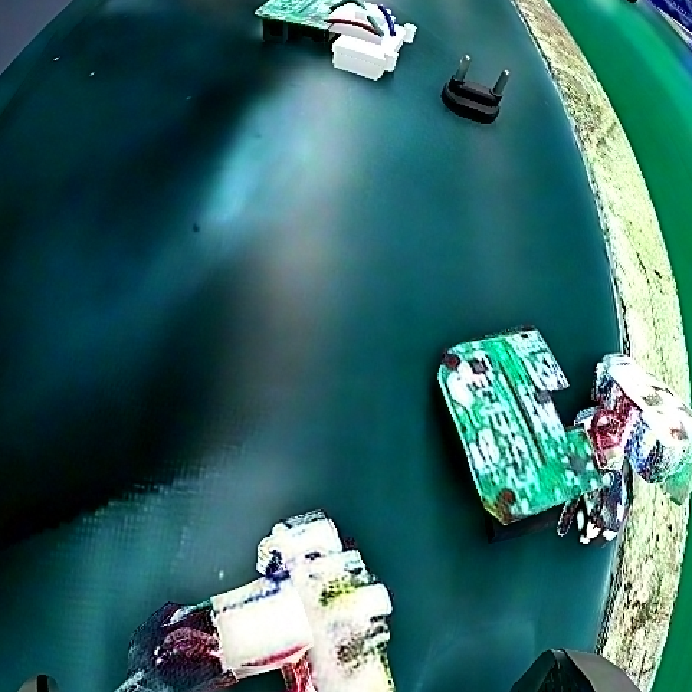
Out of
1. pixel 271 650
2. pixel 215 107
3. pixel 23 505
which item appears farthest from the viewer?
pixel 215 107

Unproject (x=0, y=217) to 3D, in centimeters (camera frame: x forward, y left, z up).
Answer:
(12.2, 13.8, 5.9)

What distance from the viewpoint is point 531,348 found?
4.65 inches

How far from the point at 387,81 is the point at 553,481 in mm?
183

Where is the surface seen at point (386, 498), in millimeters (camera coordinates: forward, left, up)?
(113, -12, -43)

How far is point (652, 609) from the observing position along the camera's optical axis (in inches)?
4.39

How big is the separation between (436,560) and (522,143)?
0.607 ft

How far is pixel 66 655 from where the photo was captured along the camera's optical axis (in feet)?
0.260

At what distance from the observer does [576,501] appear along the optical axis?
89 millimetres

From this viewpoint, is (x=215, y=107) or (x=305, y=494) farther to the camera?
(x=215, y=107)

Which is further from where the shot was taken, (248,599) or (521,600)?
(521,600)

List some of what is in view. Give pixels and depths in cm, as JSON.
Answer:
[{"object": "electronic assembly", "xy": [312, 574], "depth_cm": 8.1}, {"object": "circuit board assembly", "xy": [361, 29], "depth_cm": 15.8}, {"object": "black round plug", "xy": [461, 95], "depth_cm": 16.8}, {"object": "beige edge strip", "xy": [633, 261], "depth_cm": 16.0}]

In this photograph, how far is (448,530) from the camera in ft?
0.371

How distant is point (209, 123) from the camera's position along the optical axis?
0.489 ft

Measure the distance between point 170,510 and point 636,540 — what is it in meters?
0.166

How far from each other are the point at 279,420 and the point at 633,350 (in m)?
0.143

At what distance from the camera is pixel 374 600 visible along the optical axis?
7.9 centimetres

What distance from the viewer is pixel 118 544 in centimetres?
9.5
